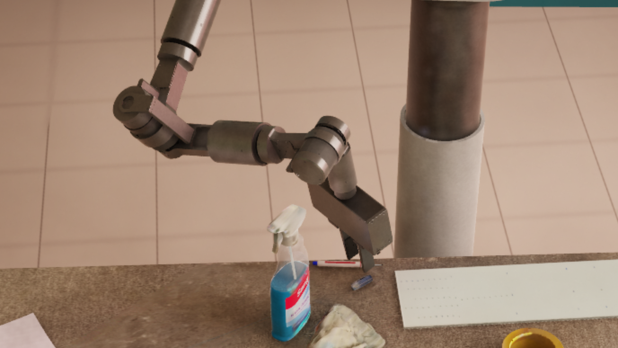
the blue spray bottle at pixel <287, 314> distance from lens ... 2.63 metres
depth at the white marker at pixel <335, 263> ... 2.81 metres
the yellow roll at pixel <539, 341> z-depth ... 2.63 metres
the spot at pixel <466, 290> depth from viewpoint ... 2.76 metres
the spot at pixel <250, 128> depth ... 2.54 metres
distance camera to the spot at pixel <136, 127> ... 2.57 metres
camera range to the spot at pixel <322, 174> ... 2.45 metres
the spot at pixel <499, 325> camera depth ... 2.71 metres
